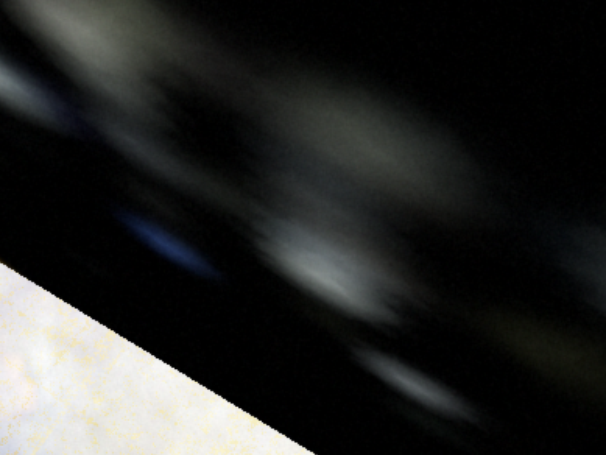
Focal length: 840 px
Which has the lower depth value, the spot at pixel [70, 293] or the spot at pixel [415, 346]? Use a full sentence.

From the camera's viewpoint, the closer of the spot at pixel [70, 293] and the spot at pixel [415, 346] is the spot at pixel [415, 346].

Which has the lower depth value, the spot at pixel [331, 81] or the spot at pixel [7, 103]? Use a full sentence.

From the camera's viewpoint, the closer of the spot at pixel [331, 81] and the spot at pixel [7, 103] is the spot at pixel [331, 81].

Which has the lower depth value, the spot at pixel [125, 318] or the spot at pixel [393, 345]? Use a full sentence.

From the camera's viewpoint, the closer of the spot at pixel [125, 318] and the spot at pixel [393, 345] is the spot at pixel [393, 345].

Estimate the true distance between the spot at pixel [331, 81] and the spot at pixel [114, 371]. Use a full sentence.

A string stretched from the spot at pixel [331, 81] to the spot at pixel [114, 371] would measure 1394 mm.

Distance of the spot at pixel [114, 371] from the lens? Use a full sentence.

The distance from the camera to the spot at pixel [114, 371] comes out to 1759 mm.

